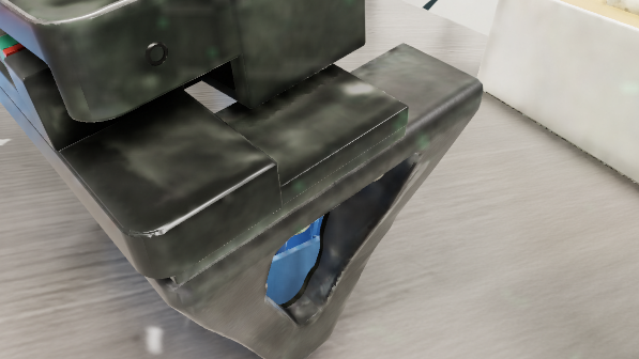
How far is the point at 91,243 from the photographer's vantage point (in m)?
0.168

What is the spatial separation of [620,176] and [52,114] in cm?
26.4

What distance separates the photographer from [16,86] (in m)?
0.072

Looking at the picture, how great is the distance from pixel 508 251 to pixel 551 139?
12.1 centimetres

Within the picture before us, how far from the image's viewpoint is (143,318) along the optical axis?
0.146 m

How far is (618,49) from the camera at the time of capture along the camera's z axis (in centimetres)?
26.6

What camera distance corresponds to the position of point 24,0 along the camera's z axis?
0.201 ft

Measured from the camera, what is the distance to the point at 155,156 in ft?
0.237

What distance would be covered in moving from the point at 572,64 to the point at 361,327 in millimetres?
196

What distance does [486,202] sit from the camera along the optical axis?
0.231 meters

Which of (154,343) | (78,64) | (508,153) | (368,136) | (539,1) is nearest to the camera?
(78,64)

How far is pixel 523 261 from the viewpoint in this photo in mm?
199

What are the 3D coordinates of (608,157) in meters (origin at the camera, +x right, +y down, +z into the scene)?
(0.131, -0.010, 0.276)

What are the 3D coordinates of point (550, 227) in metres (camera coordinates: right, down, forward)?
(0.085, 0.017, 0.222)

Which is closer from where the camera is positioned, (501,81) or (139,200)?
(139,200)

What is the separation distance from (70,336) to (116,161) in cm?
8.3

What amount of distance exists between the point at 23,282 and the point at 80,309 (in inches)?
0.73

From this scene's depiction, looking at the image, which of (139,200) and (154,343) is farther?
(154,343)

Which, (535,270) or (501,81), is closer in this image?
(535,270)

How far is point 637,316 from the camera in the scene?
0.182 metres

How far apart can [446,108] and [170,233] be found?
0.050 metres

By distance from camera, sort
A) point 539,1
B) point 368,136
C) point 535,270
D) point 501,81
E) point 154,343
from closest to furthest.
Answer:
point 368,136 < point 154,343 < point 535,270 < point 539,1 < point 501,81

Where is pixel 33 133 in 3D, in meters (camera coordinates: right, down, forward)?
(-0.040, -0.007, 0.081)
